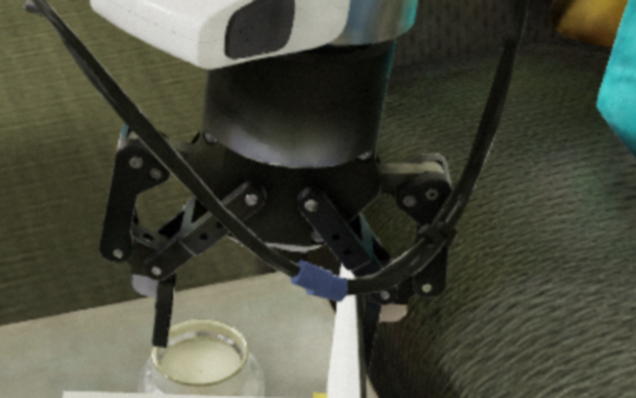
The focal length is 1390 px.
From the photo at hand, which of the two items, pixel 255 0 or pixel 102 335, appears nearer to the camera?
pixel 255 0

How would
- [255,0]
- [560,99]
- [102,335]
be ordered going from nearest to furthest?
[255,0], [102,335], [560,99]

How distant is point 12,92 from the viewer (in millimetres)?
2013

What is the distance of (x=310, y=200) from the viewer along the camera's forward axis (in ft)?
1.911

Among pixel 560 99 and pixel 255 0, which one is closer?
pixel 255 0

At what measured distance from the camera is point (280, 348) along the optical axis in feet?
3.124

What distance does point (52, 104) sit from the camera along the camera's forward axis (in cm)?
199.1

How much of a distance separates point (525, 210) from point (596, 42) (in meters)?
0.293

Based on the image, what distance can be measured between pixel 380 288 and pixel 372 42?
95 mm

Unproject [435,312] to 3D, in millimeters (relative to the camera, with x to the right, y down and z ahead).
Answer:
(89, 86, 1051)

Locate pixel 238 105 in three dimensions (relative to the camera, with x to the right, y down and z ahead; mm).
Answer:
(-31, -37, 548)

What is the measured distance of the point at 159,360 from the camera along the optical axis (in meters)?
0.864

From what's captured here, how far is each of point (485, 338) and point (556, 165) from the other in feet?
0.656

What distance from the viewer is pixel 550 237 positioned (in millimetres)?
1073

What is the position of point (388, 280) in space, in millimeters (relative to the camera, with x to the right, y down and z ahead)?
(28, 32, 542)

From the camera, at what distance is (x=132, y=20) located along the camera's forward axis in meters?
0.497

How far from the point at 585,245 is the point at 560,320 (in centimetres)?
8.4

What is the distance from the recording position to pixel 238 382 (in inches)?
33.44

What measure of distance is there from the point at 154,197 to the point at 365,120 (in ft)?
4.220

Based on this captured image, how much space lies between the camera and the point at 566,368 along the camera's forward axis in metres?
0.974

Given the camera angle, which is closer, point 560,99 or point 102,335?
point 102,335

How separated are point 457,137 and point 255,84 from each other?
0.657m

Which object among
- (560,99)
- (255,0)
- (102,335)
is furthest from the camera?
(560,99)
